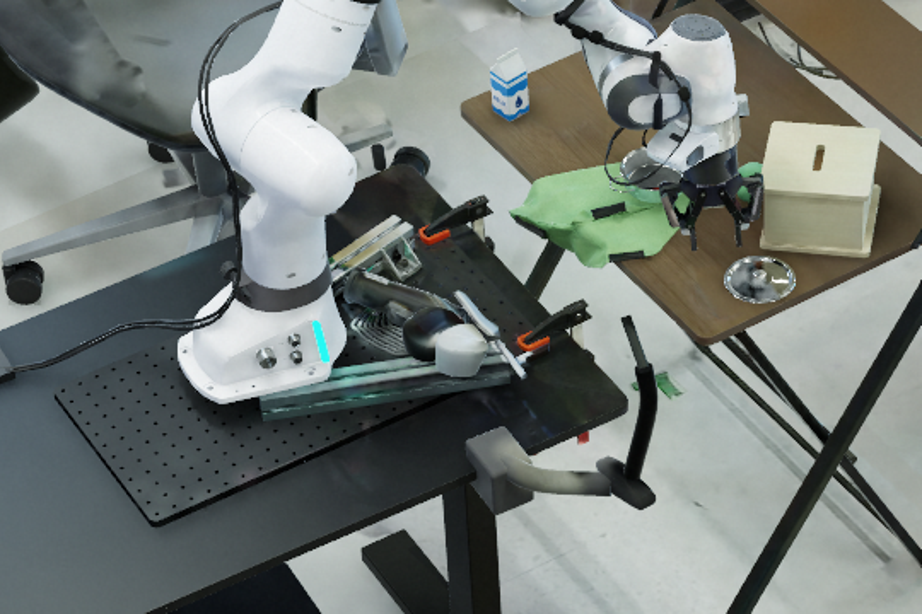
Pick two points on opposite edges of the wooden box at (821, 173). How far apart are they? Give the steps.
True size ≈ 18.3 cm
Edge pixels: (816, 253), (825, 124)
Apparent size = √((825 - 816)² + (253 - 124)²) = 129 px
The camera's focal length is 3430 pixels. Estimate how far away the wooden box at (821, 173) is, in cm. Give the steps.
Depth = focal length × true size / apparent size = 3430 × 18.3 / 129 = 486.6 cm
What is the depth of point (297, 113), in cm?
430.9
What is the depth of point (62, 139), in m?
6.178
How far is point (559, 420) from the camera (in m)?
4.492
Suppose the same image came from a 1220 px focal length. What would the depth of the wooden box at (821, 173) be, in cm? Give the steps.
Depth = focal length × true size / apparent size = 1220 × 18.3 / 129 = 173.1 cm
